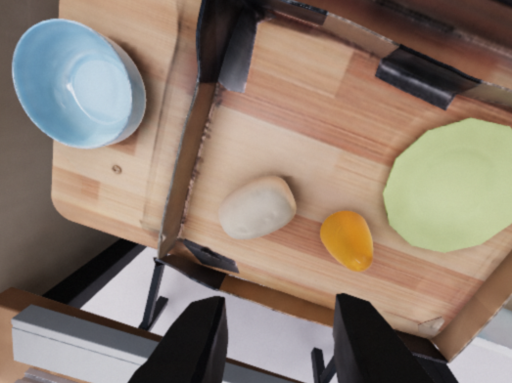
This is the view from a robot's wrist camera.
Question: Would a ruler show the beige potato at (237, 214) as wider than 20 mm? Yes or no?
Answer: yes

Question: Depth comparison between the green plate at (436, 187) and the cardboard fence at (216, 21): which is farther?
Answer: The green plate sits farther back.

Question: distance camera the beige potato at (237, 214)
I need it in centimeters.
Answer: It's roughly 15.3 cm from the lens.

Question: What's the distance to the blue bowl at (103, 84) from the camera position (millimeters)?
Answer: The depth is 166 mm.

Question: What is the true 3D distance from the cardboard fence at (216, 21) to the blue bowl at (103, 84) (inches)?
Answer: I'd say 3.6 in.

